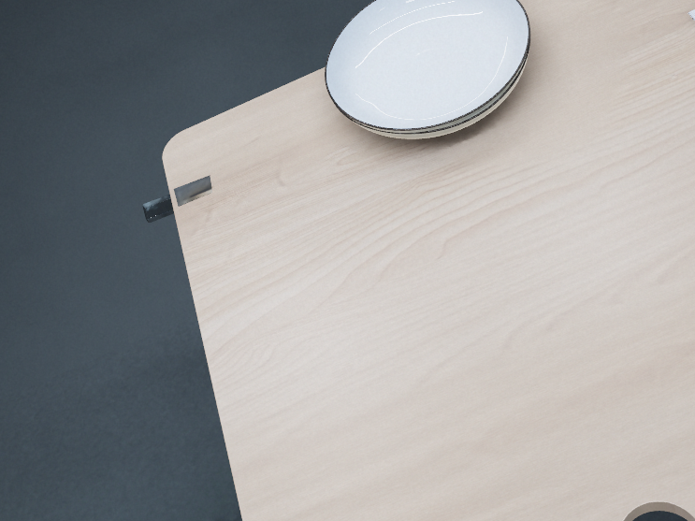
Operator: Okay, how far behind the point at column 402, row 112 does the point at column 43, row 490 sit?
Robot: 72 centimetres
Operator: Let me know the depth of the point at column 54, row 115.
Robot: 206 centimetres
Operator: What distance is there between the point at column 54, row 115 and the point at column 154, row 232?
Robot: 47 centimetres
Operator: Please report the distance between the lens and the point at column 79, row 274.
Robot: 178 centimetres
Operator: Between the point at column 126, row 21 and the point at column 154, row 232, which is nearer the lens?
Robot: The point at column 154, row 232
